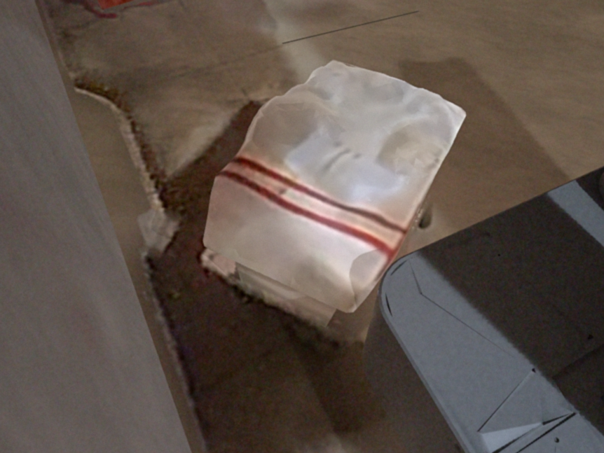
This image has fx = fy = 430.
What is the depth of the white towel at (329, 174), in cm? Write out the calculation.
Actual span ≈ 21.7 cm
Opposite edges: (246, 133), (415, 217)
Span in the image = √((415 - 246)² + (217 - 133)²) = 189 px
Distance from the camera = focal length · actual span / span in the image = 430 · 21.7 / 189 = 49.4 cm
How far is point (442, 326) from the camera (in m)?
0.375
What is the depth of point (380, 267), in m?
0.455
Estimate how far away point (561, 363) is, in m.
0.366
